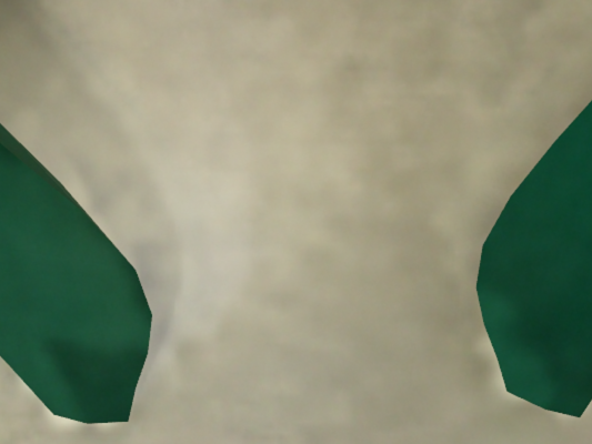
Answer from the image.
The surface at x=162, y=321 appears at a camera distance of 3 inches.
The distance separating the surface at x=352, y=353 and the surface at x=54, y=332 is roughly 1 inch.
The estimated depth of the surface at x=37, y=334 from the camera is 3 inches.
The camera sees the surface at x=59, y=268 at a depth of 3 inches.
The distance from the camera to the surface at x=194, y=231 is 3 inches.
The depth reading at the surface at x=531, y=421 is 3 inches.
